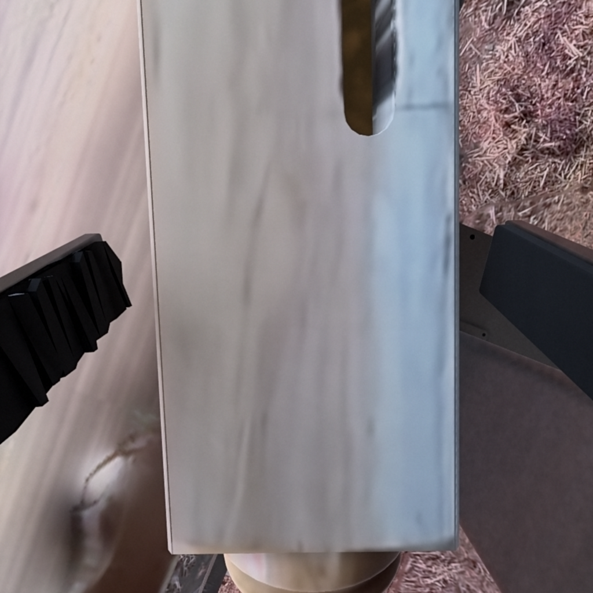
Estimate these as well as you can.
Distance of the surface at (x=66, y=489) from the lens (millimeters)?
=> 154 mm
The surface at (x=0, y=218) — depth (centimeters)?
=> 14.7 cm
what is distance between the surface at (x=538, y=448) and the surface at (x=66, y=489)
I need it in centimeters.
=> 27.7 cm
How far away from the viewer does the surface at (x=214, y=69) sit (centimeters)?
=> 7.7 cm
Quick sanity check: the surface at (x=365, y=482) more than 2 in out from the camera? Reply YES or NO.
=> YES
